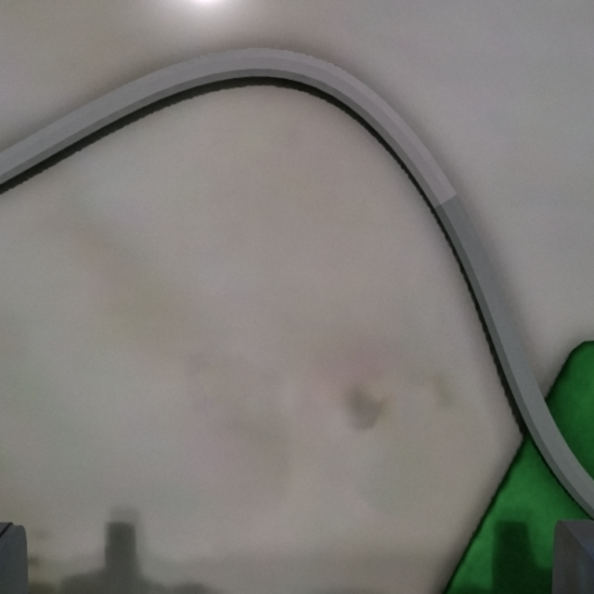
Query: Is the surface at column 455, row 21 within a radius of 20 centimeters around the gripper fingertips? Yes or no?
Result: Yes.
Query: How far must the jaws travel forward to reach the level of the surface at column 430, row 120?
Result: 62 millimeters.
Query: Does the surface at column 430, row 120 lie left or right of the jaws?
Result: Right.
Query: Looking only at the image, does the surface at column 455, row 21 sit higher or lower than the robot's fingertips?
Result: Higher.
